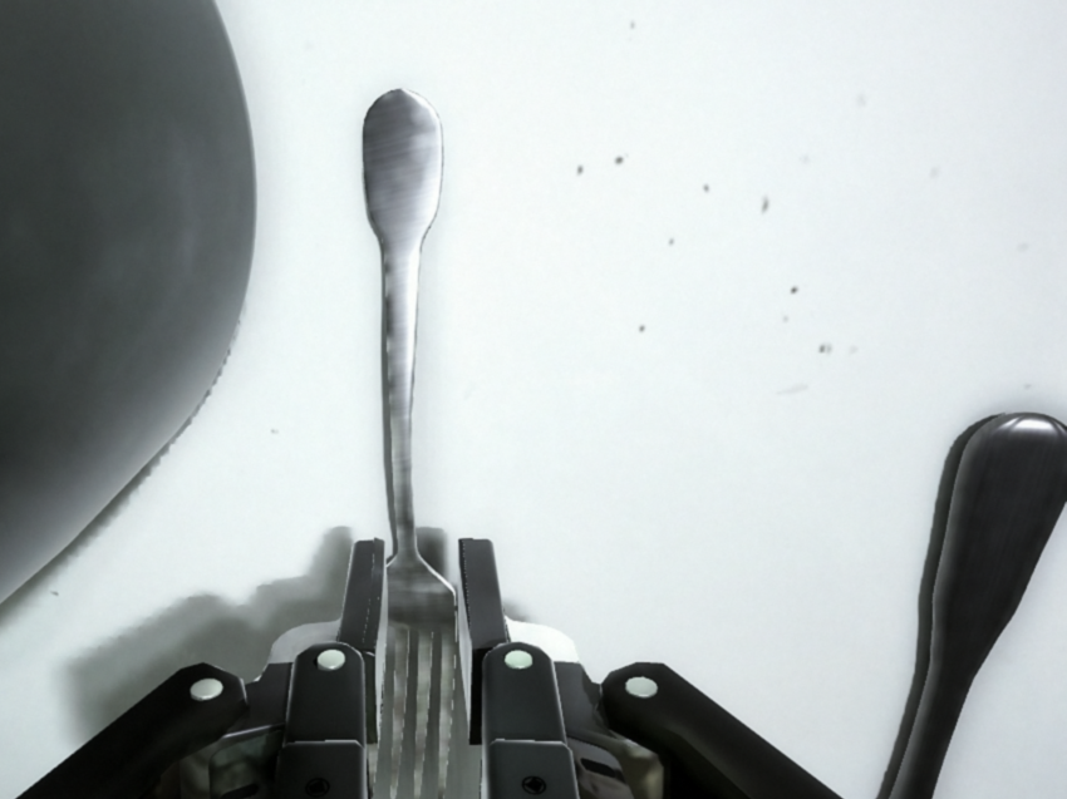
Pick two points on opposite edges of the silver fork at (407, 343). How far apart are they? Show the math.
Physical span ≈ 17.4 cm
Endpoints: (401, 89), (420, 783)
Span in pixels = √((420 − 401)² + (783 − 89)²) = 694 px
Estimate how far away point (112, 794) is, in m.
0.122
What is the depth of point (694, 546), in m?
0.219
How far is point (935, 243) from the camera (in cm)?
18.3
